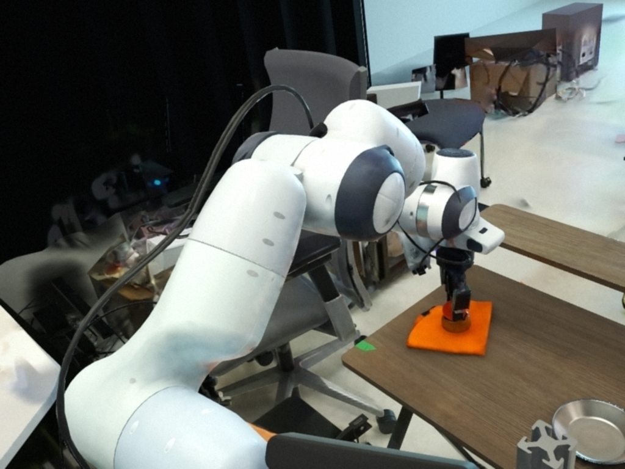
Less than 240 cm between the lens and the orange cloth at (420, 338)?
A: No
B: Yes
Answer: B
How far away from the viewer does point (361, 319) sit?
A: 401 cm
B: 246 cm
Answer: B
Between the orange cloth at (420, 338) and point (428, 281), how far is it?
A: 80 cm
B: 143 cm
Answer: B
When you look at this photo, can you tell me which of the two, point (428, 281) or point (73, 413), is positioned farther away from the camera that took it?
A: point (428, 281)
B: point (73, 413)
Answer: A
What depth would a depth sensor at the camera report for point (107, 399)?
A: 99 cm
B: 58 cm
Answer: B
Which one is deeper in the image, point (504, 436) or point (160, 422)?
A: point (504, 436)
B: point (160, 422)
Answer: A
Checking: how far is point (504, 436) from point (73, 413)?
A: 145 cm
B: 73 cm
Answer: B
